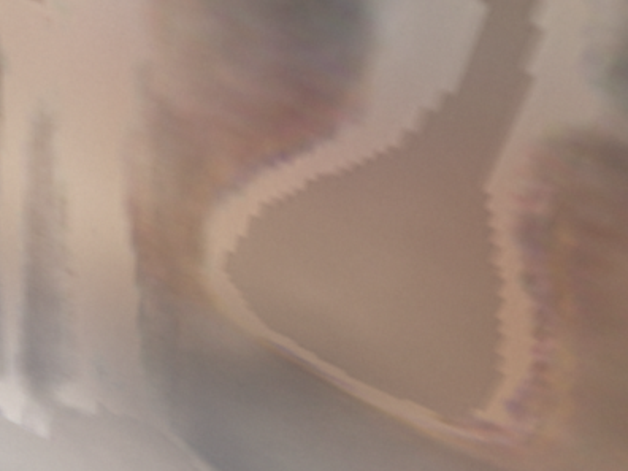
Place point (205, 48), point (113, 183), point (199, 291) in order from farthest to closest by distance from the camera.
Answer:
1. point (199, 291)
2. point (113, 183)
3. point (205, 48)

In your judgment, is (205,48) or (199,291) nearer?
(205,48)

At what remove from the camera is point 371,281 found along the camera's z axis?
35.4cm

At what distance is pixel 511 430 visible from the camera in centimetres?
38.5

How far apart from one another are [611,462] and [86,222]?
0.12 m

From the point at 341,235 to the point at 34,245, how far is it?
9.3cm

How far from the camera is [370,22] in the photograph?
27.9 centimetres

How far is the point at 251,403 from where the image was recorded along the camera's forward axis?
43.4cm

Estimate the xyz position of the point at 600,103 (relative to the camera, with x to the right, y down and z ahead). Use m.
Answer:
(0.044, -0.020, 0.272)

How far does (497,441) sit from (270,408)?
63mm

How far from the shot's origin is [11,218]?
1.302 feet

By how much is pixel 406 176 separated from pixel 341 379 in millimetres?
95

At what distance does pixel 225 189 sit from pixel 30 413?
0.18 meters

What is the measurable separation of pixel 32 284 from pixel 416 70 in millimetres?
168

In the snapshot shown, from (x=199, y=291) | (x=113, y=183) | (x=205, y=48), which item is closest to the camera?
(x=205, y=48)

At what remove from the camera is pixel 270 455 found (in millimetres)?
457

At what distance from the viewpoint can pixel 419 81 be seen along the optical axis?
0.942 ft

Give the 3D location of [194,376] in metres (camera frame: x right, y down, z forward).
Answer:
(-0.029, 0.034, 0.434)

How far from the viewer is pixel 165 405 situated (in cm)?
45.9

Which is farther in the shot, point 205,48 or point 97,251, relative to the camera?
point 97,251

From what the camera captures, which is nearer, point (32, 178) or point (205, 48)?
point (205, 48)

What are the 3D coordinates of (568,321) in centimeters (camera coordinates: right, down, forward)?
(4.8, 1.6, 33.5)

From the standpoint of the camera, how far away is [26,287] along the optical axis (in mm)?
429
